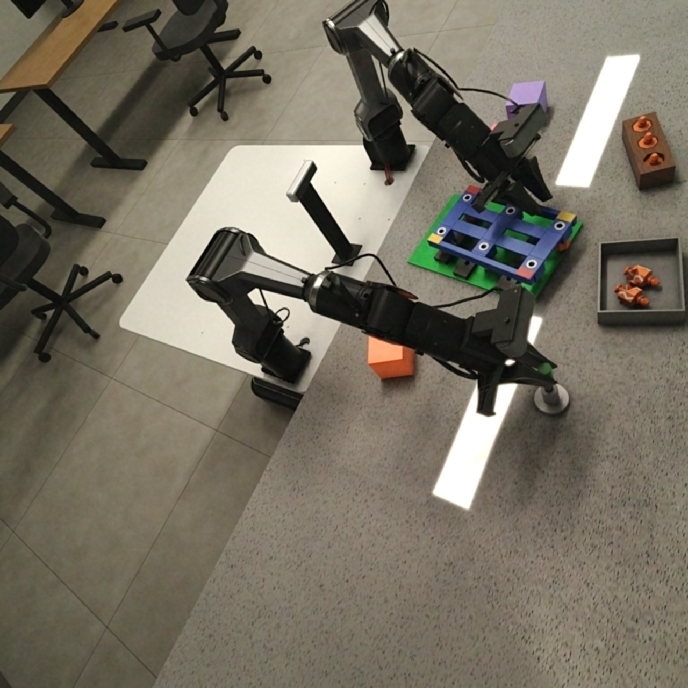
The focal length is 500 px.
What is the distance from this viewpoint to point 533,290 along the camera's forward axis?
0.798 metres

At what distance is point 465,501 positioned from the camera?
696mm

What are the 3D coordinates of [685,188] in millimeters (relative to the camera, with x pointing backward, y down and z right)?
(-776, -243, 534)

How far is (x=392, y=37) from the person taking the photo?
782 mm

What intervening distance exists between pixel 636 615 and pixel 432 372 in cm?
40.5

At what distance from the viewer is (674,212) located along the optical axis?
0.765 meters

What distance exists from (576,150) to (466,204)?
235mm

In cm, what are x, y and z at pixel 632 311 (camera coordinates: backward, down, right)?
(-68.7, -4.5, 40.0)

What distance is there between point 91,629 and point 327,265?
168.9cm

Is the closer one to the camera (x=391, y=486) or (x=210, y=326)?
(x=391, y=486)

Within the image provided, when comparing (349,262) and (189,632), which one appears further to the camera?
(189,632)

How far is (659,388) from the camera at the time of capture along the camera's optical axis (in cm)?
65.9

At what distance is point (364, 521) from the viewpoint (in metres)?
0.742

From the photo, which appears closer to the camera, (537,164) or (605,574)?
(605,574)

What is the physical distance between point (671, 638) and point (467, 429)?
0.328 meters

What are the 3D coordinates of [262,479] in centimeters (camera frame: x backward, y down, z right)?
(-85.0, 23.3, -14.0)

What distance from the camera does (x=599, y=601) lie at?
1.907 ft

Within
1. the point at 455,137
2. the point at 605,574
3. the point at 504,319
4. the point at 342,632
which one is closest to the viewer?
the point at 504,319

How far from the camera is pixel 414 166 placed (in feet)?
3.930

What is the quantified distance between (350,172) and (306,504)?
86.2 centimetres

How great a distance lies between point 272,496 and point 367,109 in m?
0.819

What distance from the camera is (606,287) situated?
2.460ft

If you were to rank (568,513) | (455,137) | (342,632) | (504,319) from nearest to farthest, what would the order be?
(504,319)
(568,513)
(342,632)
(455,137)
